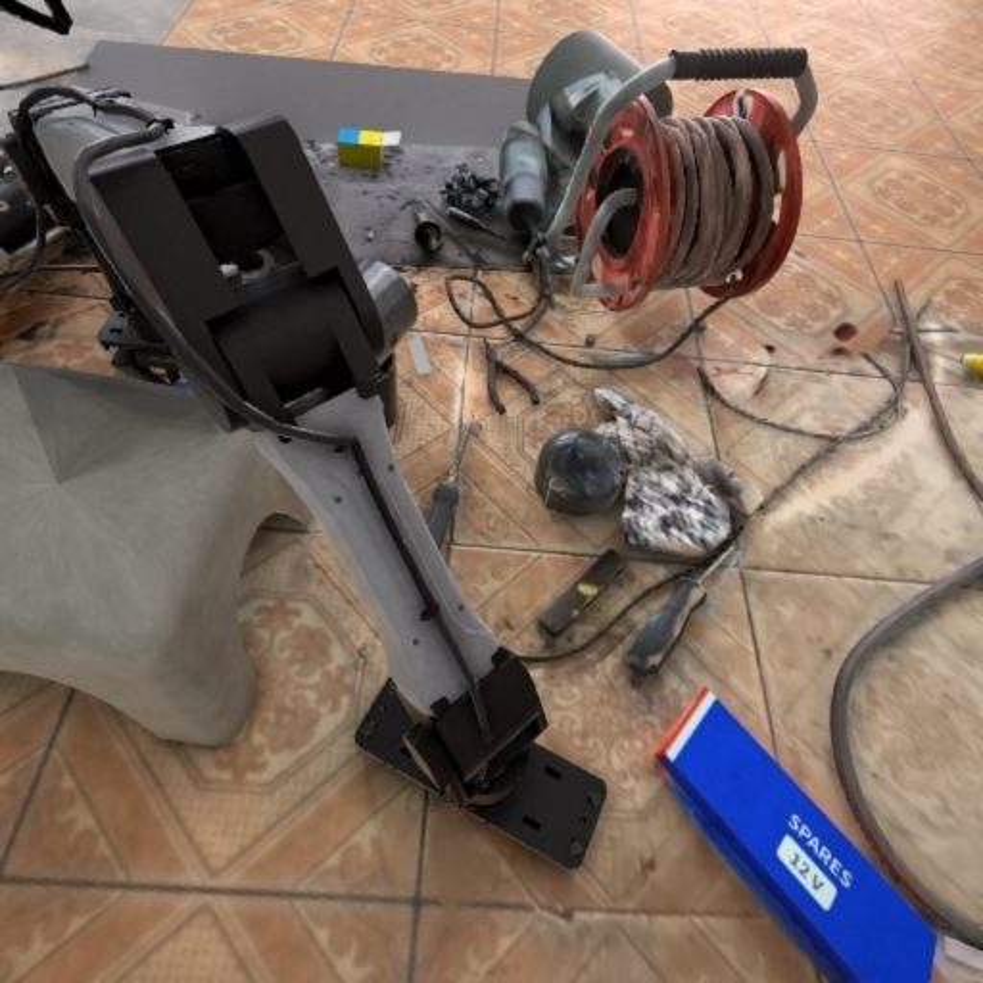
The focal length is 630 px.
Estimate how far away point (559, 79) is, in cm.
91.9
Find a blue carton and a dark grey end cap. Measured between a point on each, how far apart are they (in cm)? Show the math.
Blue carton: pixel (816, 891), depth ~ 47.3 cm
Dark grey end cap: pixel (592, 461), depth ~ 63.5 cm
Offset in the image plane ~ 36.2 cm
Depth offset = 63.5 - 47.3 = 16.2 cm
Distance = sqrt(offset in the image plane**2 + depth offset**2) = sqrt(36.2**2 + 16.2**2) = 39.7 cm
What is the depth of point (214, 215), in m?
0.297
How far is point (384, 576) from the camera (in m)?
0.347
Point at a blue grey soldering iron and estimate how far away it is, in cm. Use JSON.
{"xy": [438, 517], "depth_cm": 62.4}
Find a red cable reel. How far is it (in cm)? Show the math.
Position in the image: (676, 221)
Edges: (682, 49), (682, 287)
Apparent size = 287 - 49 = 238 px
Physical size ~ 23.9 cm
Depth = focal length * physical size / apparent size = 630 * 23.9 / 238 = 63.3 cm
